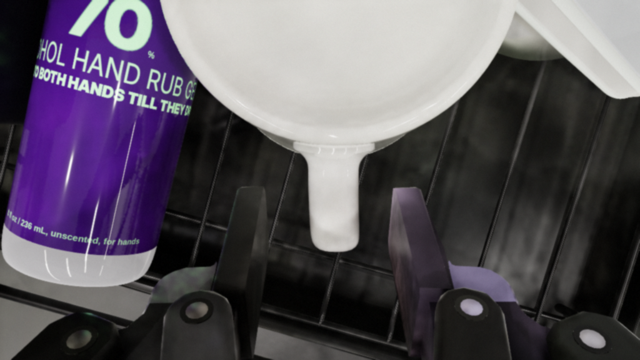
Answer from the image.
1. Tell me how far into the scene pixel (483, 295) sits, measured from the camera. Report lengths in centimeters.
about 8.8 cm
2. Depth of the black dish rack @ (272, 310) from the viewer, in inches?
about 7.4 in
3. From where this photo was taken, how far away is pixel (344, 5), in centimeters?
about 9.9 cm
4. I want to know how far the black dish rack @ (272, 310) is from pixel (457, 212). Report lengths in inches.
about 3.6 in
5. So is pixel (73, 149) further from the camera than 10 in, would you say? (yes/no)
no
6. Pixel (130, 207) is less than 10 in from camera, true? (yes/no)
yes
